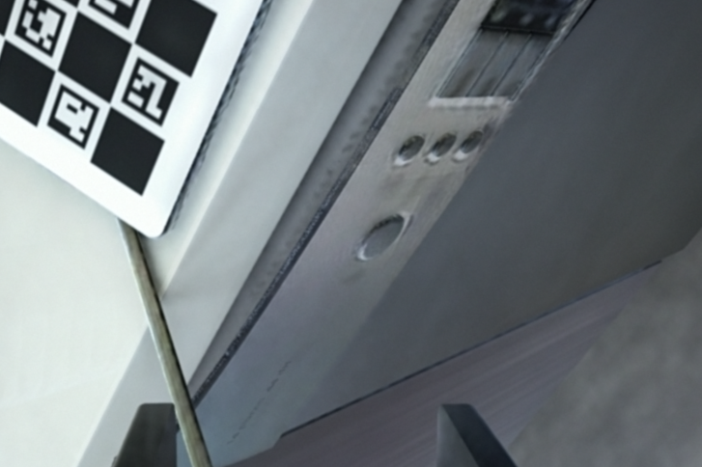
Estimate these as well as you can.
Teleop check — nudging the hand 13 centimeters forward, would it still be short of the long thin rod? Yes or no? No
Alignment to the long thin rod, two components please: lateral and vertical. Correction is 2.6 centimeters to the left and 3.8 centimeters down.
State the lateral offset of point (284, 56) with respect to the gripper tips. 0.2 centimeters to the left to line up with point (284, 56).
What up/down adjustment of the end effector, in its own frame, centers it on point (284, 56)? 7.8 centimeters up in the wrist view.
How far forward must the end effector still travel before its fingertips draw even with point (284, 56)? I'd say 7.3 centimeters.
